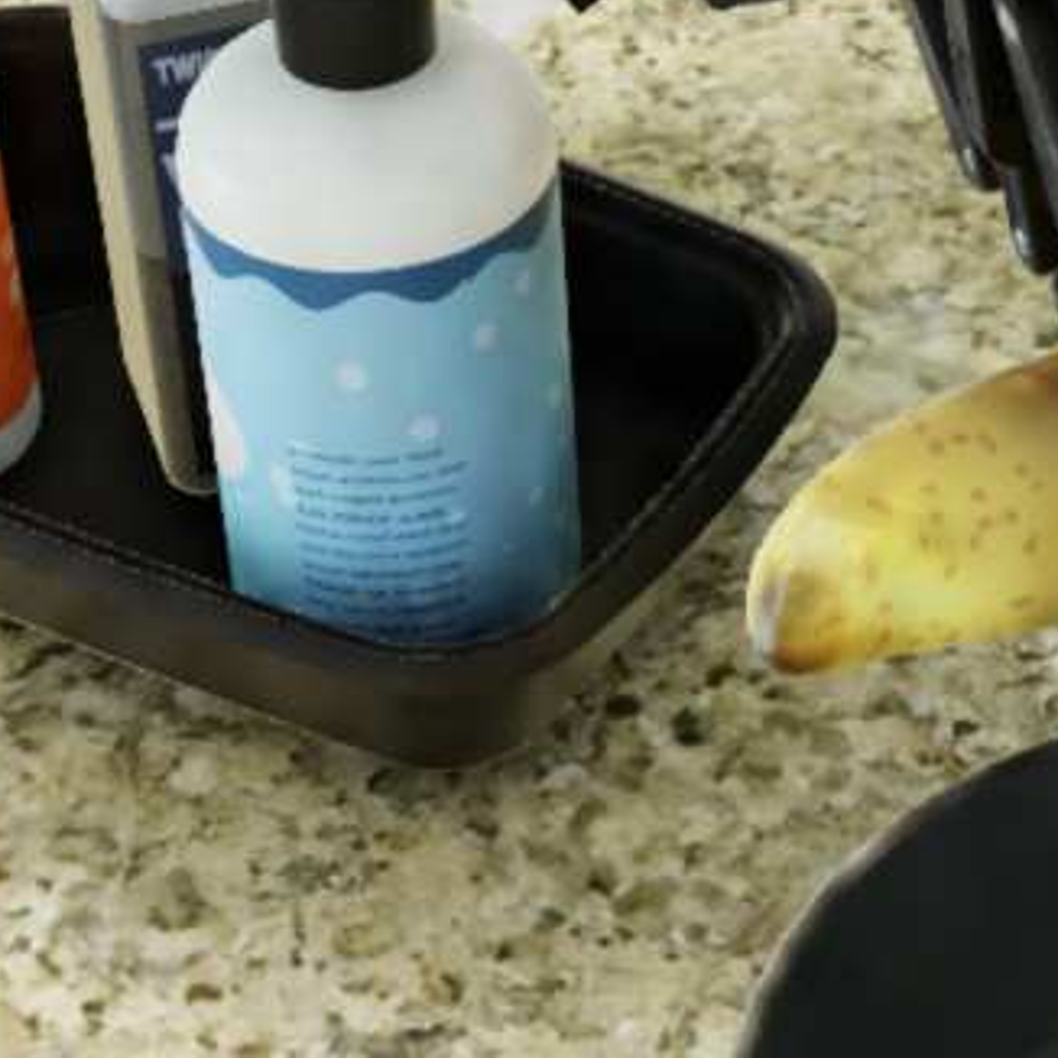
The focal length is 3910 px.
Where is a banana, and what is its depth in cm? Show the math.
Pixel: (962, 556)
Endpoints: (924, 406), (983, 642)
Size in pixels = sqrt((983 - 924)^2 + (642 - 406)^2) = 243 px
Real size: about 3.6 cm
Depth = focal length * real size / size in pixels = 3910 * 3.6 / 243 = 57.9 cm
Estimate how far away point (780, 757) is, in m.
0.718
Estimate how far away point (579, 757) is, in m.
0.720
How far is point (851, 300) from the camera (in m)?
0.825
